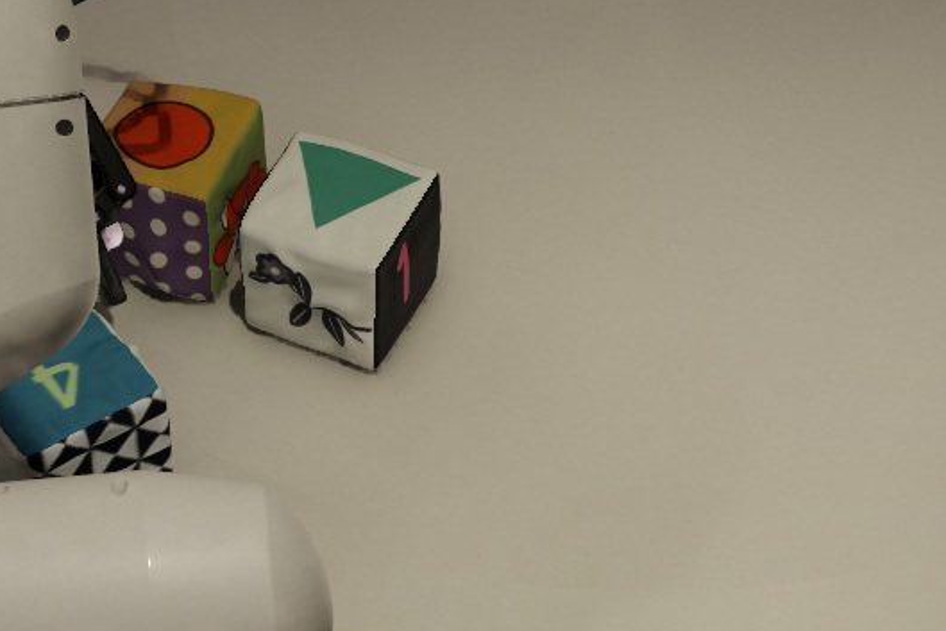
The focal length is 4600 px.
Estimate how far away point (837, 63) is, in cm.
247.4
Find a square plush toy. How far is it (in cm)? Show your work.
Location: (365, 217)
Opposite edges: (303, 344), (373, 150)
Size in pixels = √((373 − 303)² + (344 − 150)²) = 206 px
True size ≈ 10.5 cm
Depth = focal length × true size / size in pixels = 4600 × 10.5 / 206 = 234.5 cm
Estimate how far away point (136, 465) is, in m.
2.24
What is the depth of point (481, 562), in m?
2.25
